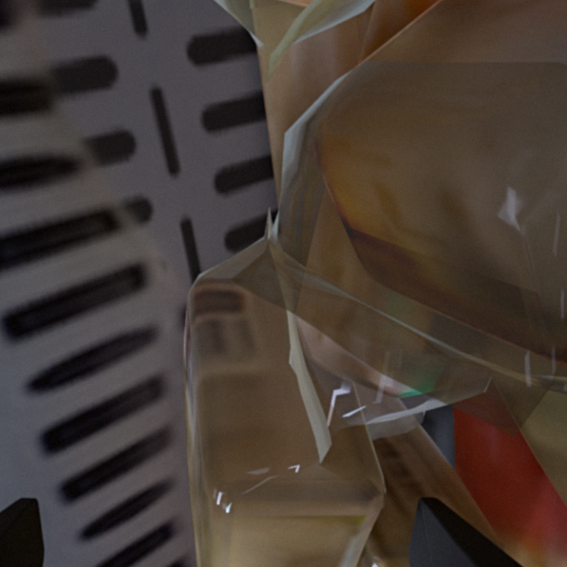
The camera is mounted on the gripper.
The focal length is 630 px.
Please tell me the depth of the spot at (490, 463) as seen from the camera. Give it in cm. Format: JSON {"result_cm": 13.7}
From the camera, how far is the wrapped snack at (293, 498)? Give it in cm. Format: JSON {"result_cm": 9.1}
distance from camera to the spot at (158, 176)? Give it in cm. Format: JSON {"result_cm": 13.9}
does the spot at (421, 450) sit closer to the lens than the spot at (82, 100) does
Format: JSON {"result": false}
